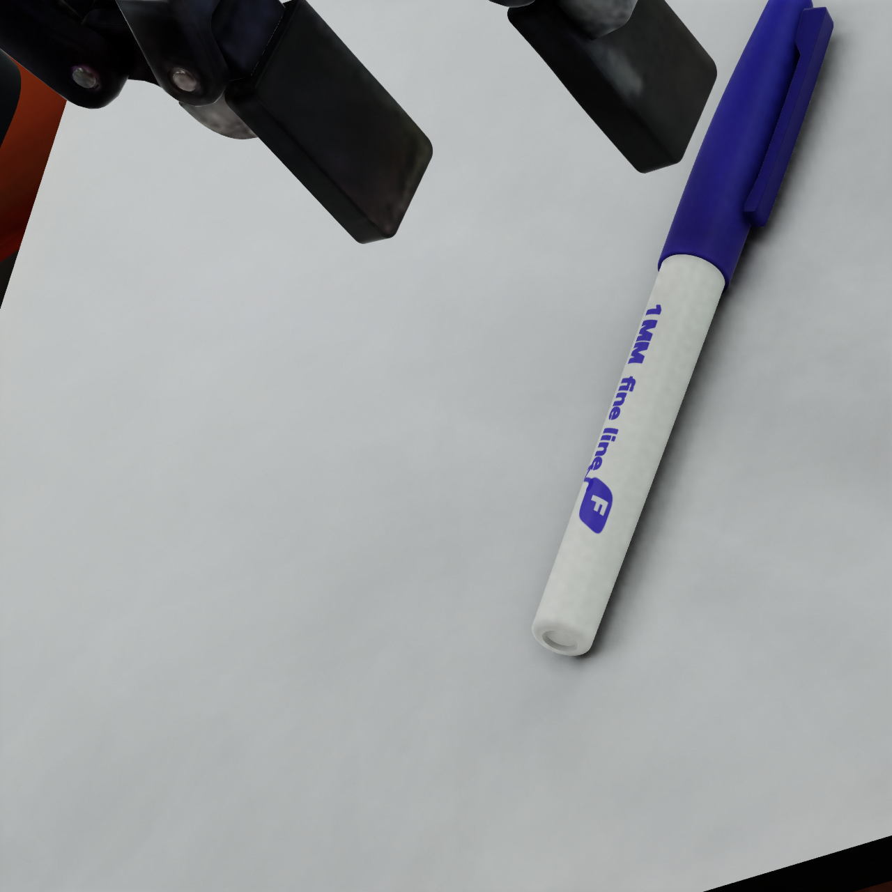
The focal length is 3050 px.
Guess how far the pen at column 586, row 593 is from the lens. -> approximately 0.476 m
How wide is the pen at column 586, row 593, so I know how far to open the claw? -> approximately 0.010 m
